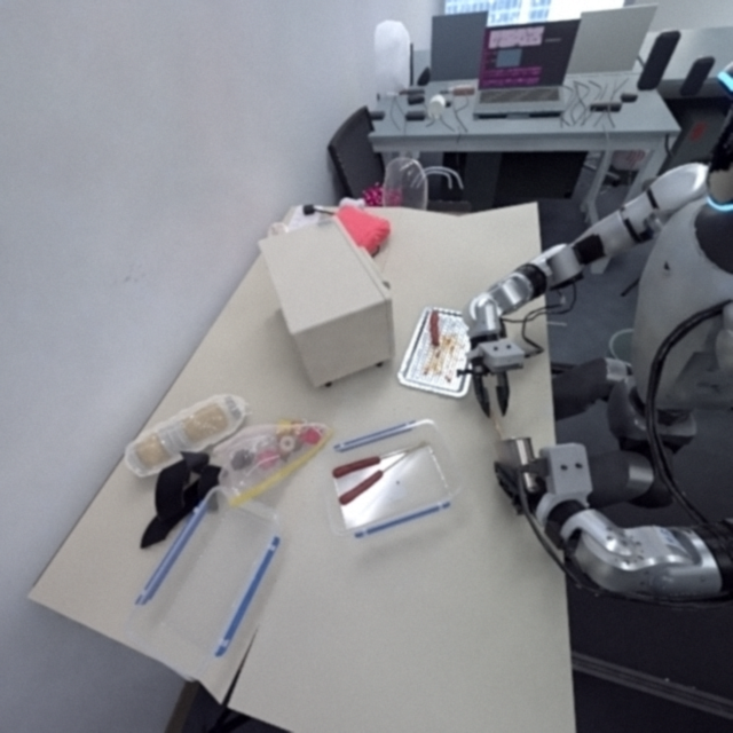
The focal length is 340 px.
which of the clear zip bag at 276,449 and pixel 401,215 does the camera see from farther away
Reply in plain English. Pixel 401,215 sits farther back.
Distance, the clear zip bag at 276,449 to the white toaster oven at 332,272? Reply in plain English. Straight line: 32.8 cm.
Which is at less depth: pixel 564,438 or the white toaster oven at 332,272? Reply in plain English. The white toaster oven at 332,272 is nearer the lens.
